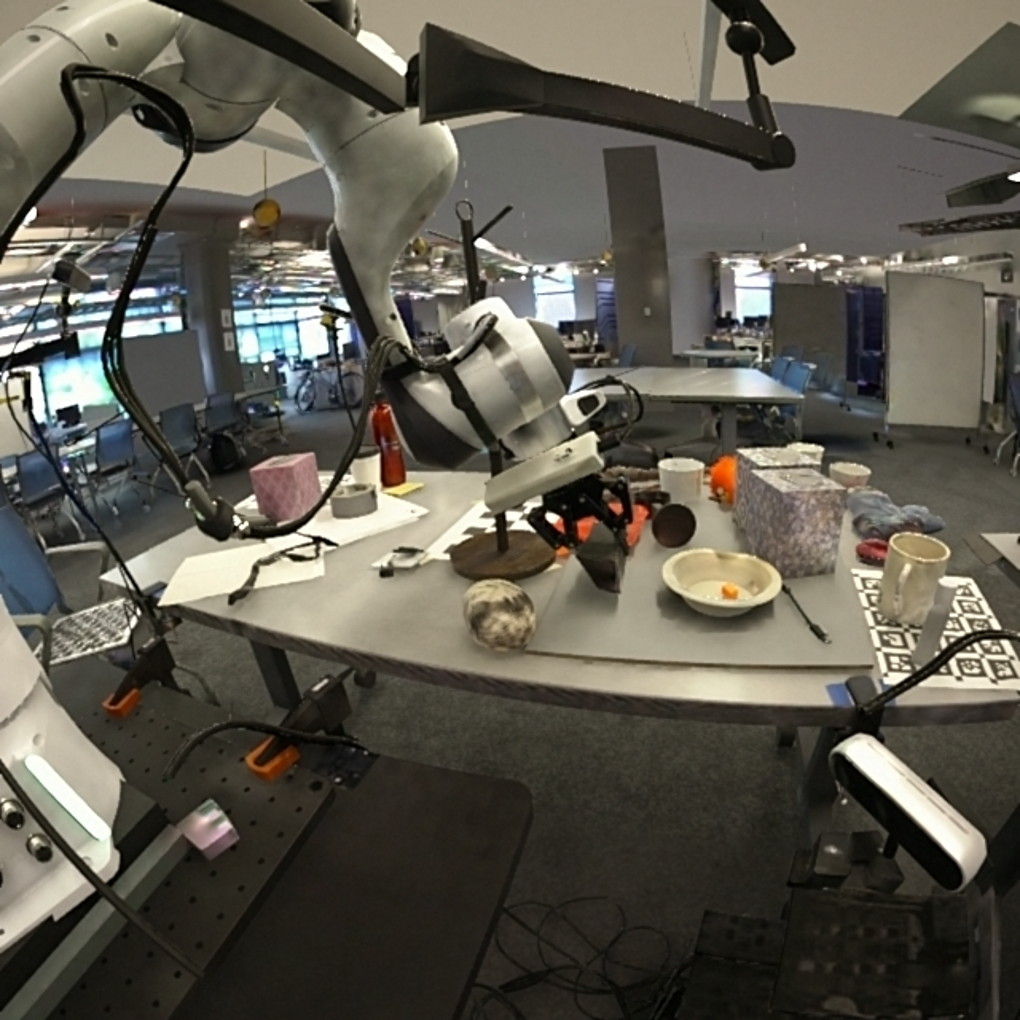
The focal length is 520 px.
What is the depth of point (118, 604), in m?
1.22
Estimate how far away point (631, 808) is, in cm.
111.5
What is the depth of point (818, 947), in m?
0.27
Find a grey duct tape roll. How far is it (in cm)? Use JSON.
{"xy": [341, 501], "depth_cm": 102.9}
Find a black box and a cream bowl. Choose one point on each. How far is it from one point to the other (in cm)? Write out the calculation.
Black box: at (608, 561), depth ≈ 61.5 cm
Cream bowl: at (757, 585), depth ≈ 62.7 cm
Difference across the image ≈ 21.2 cm
Depth difference = 62.7 − 61.5 = 1.2 cm
Straight-line distance = √(difference across the image² + depth difference²) = √(21.2² + 1.2²) = 21.2 cm
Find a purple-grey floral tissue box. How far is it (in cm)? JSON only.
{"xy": [789, 526], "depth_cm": 63.0}
